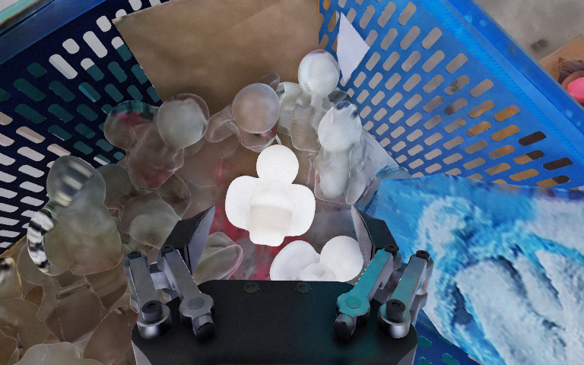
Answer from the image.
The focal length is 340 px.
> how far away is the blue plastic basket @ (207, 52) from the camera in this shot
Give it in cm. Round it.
29 cm
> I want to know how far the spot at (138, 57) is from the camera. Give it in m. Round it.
0.26 m
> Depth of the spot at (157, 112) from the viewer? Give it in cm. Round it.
32 cm
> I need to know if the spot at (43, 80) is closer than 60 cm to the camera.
yes
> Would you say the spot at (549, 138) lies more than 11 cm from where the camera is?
yes
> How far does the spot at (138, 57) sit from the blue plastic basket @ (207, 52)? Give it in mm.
58 mm
